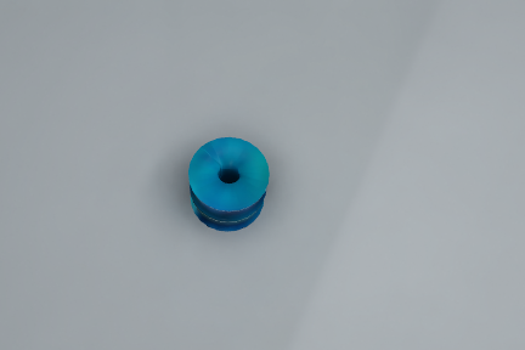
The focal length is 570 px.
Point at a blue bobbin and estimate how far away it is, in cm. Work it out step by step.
Location: (226, 187)
Opposite edges: (229, 137), (229, 232)
Size in pixels = 232 - 137 = 95 px
True size ≈ 2.6 cm
Depth = focal length × true size / size in pixels = 570 × 2.6 / 95 = 15.6 cm
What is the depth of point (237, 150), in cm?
14.9
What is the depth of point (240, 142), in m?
0.15
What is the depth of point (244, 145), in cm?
15.0
